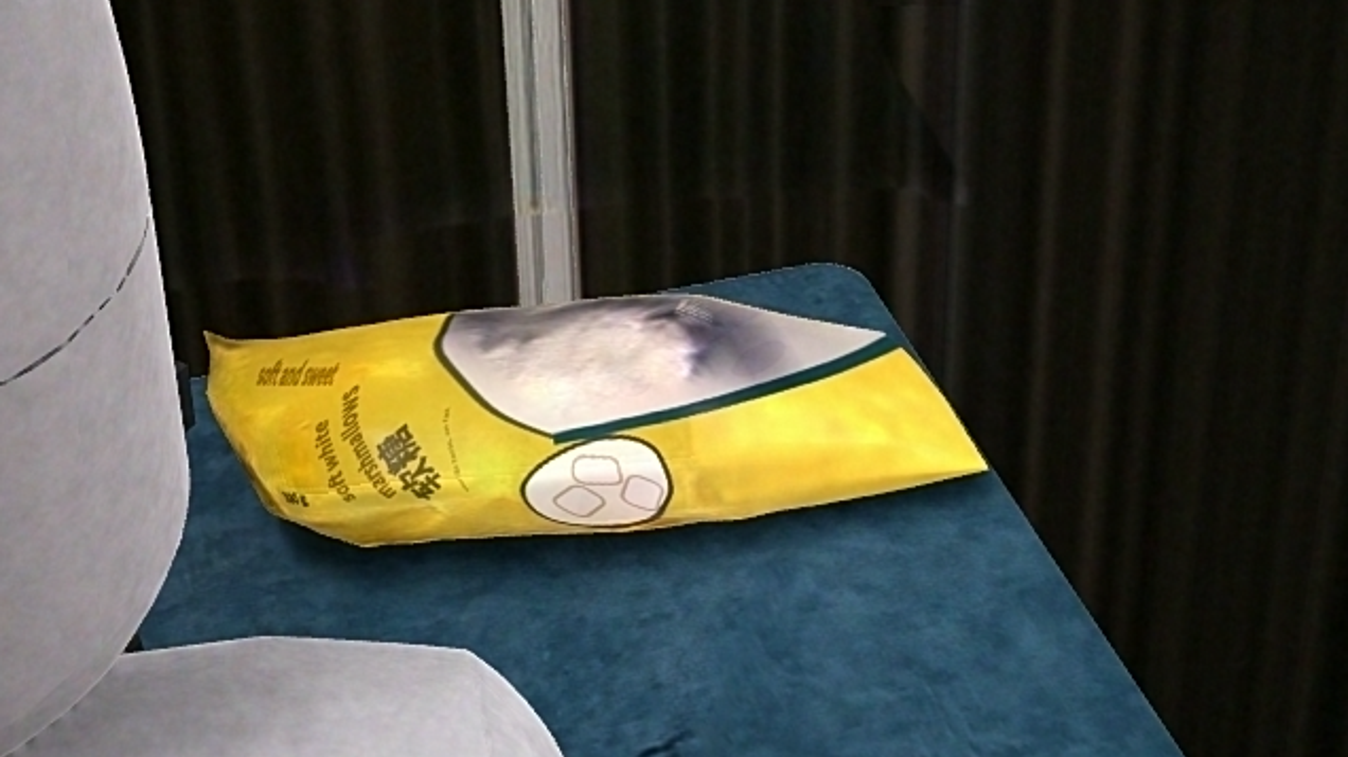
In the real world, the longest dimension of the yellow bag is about 0.3 m.
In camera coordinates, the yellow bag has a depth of 1.3 m.
